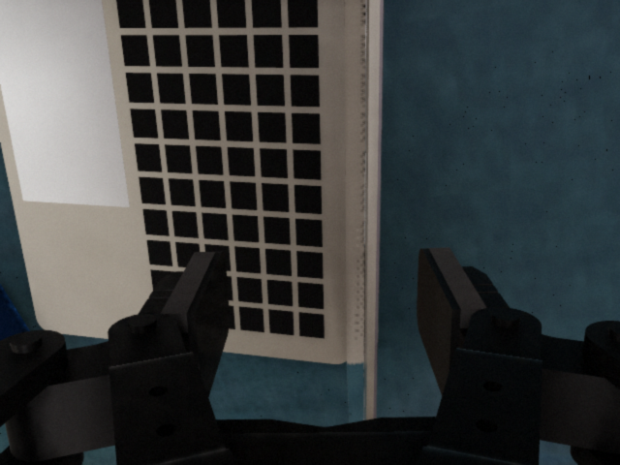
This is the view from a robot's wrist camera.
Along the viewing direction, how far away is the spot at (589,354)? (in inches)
Roughly 4.2 in.

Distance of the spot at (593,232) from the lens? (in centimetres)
It's roughly 33.1 cm from the lens.

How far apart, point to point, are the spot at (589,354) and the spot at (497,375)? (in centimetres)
roughly 2.9 cm

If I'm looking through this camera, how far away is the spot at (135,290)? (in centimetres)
Its depth is about 39.6 cm.

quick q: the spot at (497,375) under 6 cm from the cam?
No

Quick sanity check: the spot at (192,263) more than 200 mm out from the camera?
No

